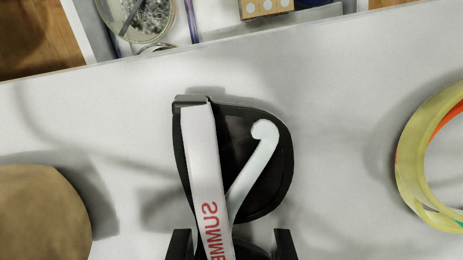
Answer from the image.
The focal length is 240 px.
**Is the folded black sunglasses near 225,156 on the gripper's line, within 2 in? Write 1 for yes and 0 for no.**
1

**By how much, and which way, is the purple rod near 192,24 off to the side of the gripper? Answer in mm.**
Left by 50 mm.

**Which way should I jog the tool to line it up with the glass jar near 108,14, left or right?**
Left.

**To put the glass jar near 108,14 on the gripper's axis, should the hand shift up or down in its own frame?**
Up.

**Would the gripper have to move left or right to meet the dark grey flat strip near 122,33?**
Left.

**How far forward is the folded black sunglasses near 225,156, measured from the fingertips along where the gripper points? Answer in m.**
Approx. 0.012 m.

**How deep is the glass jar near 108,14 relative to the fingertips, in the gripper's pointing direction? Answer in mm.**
Approx. 215 mm.

